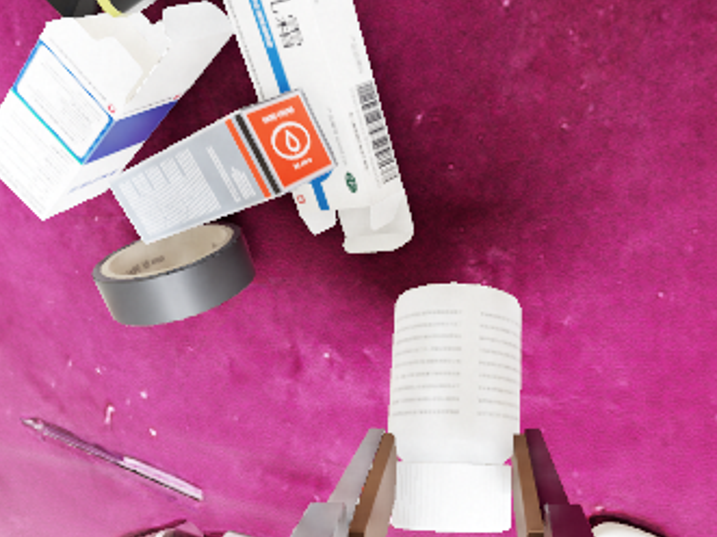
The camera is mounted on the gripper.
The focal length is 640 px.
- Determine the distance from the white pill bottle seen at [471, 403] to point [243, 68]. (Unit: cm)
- My estimate is 16.3 centimetres.
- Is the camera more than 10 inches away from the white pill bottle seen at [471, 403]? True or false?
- false
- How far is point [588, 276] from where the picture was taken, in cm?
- Somewhere near 22.5 centimetres.
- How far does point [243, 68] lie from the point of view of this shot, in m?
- I'd estimate 0.253 metres.
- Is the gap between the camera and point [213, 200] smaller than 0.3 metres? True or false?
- true
